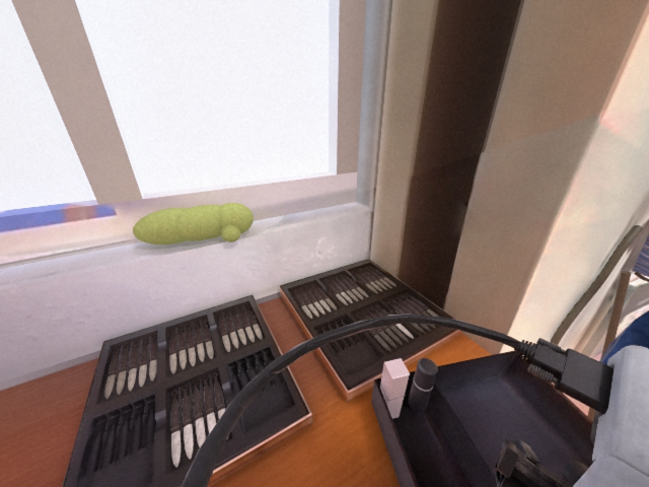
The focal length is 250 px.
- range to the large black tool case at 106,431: 27.4 centimeters
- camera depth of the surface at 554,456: 26.1 centimeters
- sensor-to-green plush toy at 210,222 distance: 39.5 centimeters
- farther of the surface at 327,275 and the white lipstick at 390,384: the surface at 327,275
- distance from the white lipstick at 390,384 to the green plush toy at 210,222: 33.2 centimeters
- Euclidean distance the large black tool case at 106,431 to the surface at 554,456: 47.3 centimeters
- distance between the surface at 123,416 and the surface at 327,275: 36.0 centimeters
